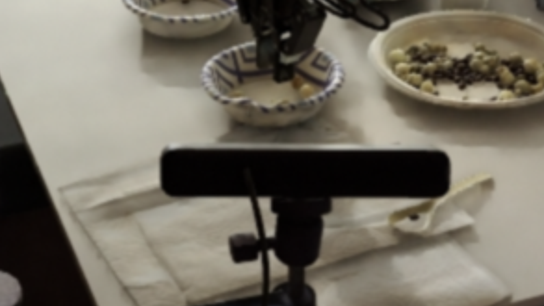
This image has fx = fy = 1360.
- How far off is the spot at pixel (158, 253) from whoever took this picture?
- 1.21 m
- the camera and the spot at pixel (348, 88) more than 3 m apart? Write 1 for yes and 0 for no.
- 0
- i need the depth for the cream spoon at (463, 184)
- 1.29 m
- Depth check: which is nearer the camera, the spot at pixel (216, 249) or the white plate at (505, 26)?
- the spot at pixel (216, 249)
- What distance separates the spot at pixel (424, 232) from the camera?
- 1.23 m
